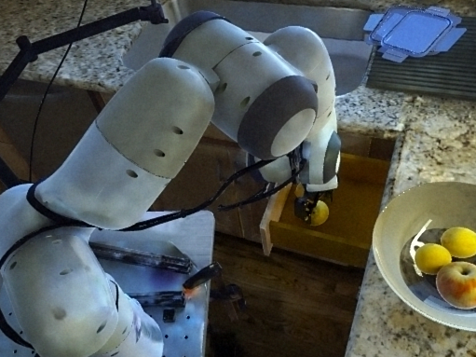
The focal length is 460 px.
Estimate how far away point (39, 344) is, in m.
0.48
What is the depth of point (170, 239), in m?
1.02
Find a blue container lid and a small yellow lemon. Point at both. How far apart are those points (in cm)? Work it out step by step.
Blue container lid: pixel (407, 28), depth ≈ 124.3 cm
Small yellow lemon: pixel (434, 261), depth ≈ 83.2 cm
Offset across the image ≈ 59.1 cm
Depth offset = 124.3 − 83.2 = 41.1 cm
Total distance = √(offset across the image² + depth offset²) = √(59.1² + 41.1²) = 72.0 cm
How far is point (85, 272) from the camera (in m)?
0.52
